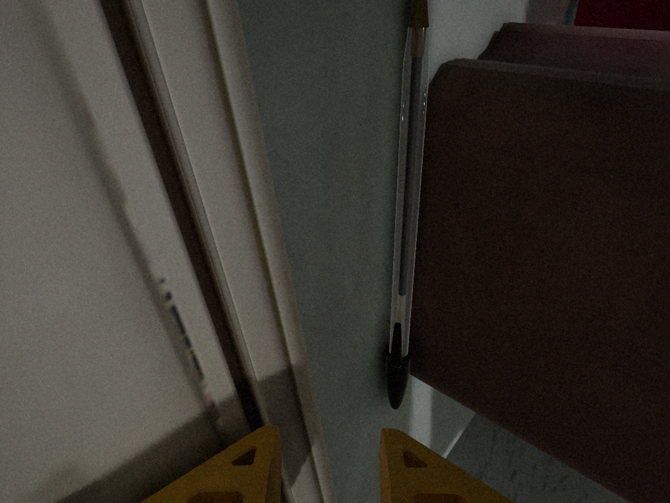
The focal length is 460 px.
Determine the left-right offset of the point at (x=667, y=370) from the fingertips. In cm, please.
right 9

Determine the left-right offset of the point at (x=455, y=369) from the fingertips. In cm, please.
right 5

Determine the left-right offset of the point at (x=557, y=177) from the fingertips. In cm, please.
right 6

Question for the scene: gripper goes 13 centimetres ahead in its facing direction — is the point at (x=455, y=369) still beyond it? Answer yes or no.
no

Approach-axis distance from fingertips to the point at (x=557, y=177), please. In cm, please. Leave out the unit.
5

